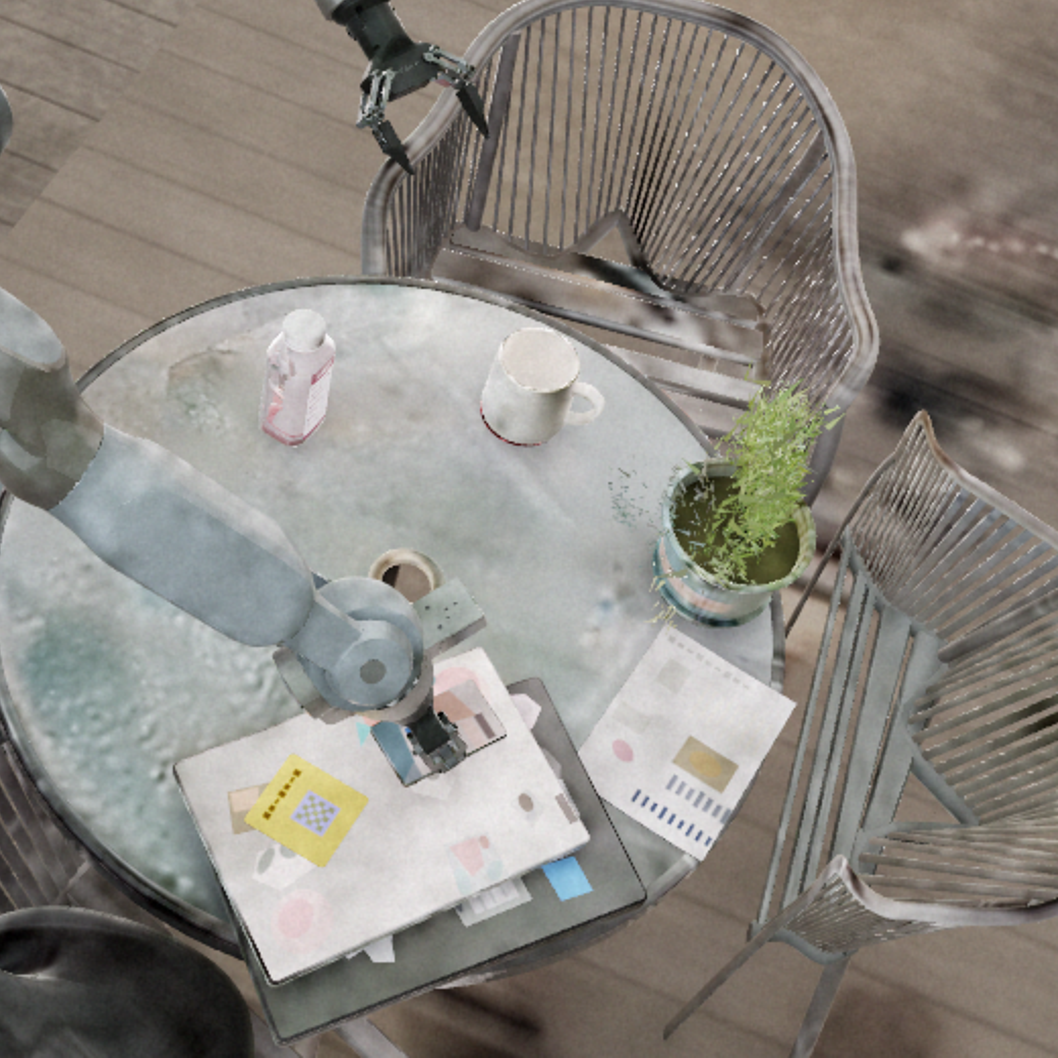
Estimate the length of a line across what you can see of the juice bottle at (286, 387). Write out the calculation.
True size ≈ 6.6 cm
Edges: (262, 384), (327, 393)
Size in pixels = √((327 - 262)² + (393 - 384)²) = 66 px
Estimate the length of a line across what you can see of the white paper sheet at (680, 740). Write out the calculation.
True size ≈ 15.3 cm
Edges: (614, 699), (749, 783)
Size in pixels = √((749 - 614)² + (783 - 699)²) = 159 px
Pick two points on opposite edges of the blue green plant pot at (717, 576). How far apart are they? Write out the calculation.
True size ≈ 15.1 cm
Edges: (663, 501), (809, 510)
Size in pixels = √((809 - 663)² + (510 - 501)²) = 146 px
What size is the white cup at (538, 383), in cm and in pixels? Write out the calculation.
True size ≈ 12.0 cm
Edges: (484, 416), (579, 360)
Size in pixels = √((579 - 484)² + (416 - 360)²) = 110 px
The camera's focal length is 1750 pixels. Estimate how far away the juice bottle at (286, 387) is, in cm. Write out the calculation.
Distance = focal length · true size / size in pixels = 1750 · 6.6 / 66 = 175.0 cm
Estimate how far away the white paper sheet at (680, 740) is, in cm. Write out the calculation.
Distance = focal length · true size / size in pixels = 1750 · 15.3 / 159 = 168.4 cm
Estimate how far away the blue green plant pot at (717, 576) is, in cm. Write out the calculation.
Distance = focal length · true size / size in pixels = 1750 · 15.1 / 146 = 181.0 cm
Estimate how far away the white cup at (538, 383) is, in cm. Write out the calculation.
Distance = focal length · true size / size in pixels = 1750 · 12.0 / 110 = 190.9 cm
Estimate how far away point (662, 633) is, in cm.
176.7
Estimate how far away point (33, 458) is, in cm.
110.9
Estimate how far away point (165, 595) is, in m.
1.160
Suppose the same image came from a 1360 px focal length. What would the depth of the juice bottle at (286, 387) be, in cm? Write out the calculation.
Distance = focal length · true size / size in pixels = 1360 · 6.6 / 66 = 136.0 cm
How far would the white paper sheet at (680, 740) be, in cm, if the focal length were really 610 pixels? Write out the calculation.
Distance = focal length · true size / size in pixels = 610 · 15.3 / 159 = 58.7 cm
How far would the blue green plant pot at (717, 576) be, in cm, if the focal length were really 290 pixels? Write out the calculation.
Distance = focal length · true size / size in pixels = 290 · 15.1 / 146 = 30.0 cm
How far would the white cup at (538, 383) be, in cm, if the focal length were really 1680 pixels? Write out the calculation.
Distance = focal length · true size / size in pixels = 1680 · 12.0 / 110 = 183.3 cm
